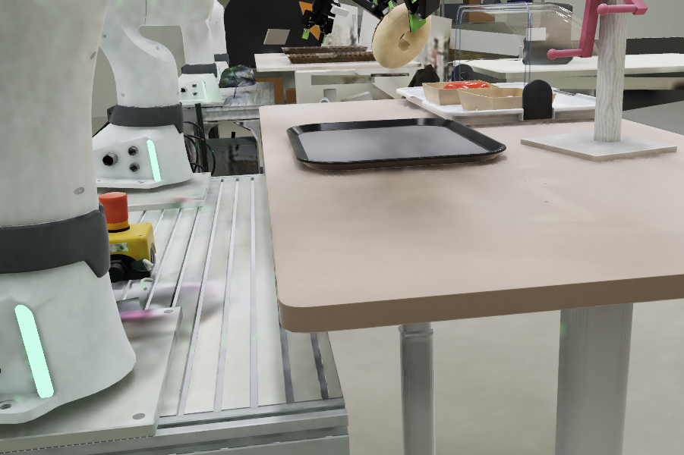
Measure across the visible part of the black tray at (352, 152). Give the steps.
True span ≈ 27.1 cm
Opposite edges: (292, 148), (491, 138)
Apparent span = √((491 − 292)² + (148 − 138)²) = 199 px
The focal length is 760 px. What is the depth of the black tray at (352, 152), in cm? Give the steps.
Depth = focal length × true span ÷ apparent span = 760 × 27.1 ÷ 199 = 103.5 cm
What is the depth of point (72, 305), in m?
0.594
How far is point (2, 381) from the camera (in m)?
0.580
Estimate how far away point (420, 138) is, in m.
1.110
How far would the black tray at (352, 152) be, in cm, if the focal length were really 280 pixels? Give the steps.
Depth = focal length × true span ÷ apparent span = 280 × 27.1 ÷ 199 = 38.1 cm
